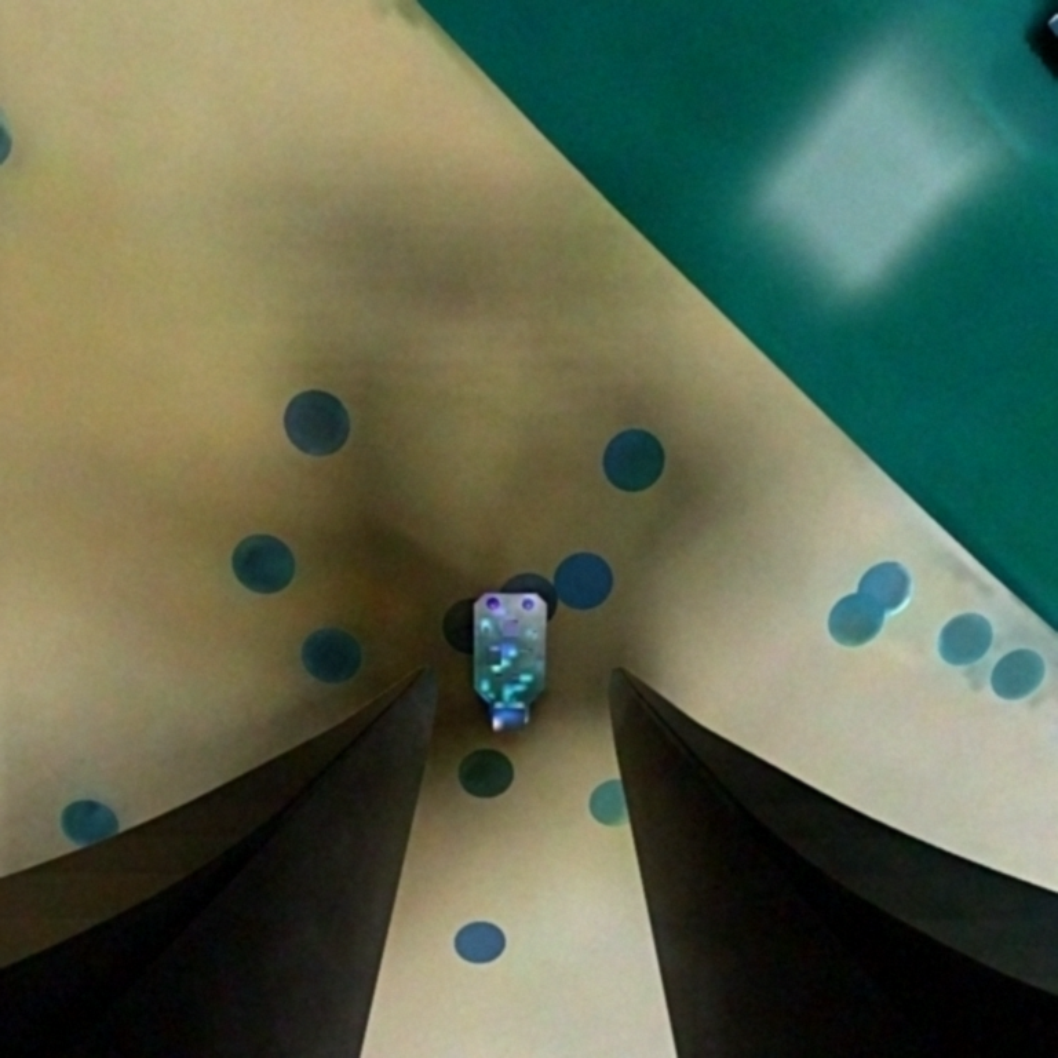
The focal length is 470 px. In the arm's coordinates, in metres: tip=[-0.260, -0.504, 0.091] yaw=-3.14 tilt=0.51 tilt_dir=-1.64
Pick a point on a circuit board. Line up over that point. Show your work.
Circuit board: pixel (524, 649)
Going straight down, the gripper lands at: (520, 639)
Error right in the picture ~ 0.000 m
Error up in the picture ~ -0.003 m
Picture right, in the arm's axes = (cos(yaw), sin(yaw)) = (cos(-3.14), sin(-3.14)) = (-1.000, -0.002)
Picture up, in the arm's axes = (-sin(yaw), cos(yaw)) = (0.002, -1.000)
Move = error right * picture right + error up * picture up = 0.000 * (-1.000, -0.002) + (-0.003) * (0.002, -1.000) = (0.000, 0.003) m
Target = tip + move = (-0.260, -0.504) + (0.000, 0.003) = (-0.260, -0.501) m
Length of the move = sqrt(0.000**2 + 0.003**2) = 0.003 m
Already lined up (within 0.02 m)? 0.003 < 0.02, so yes
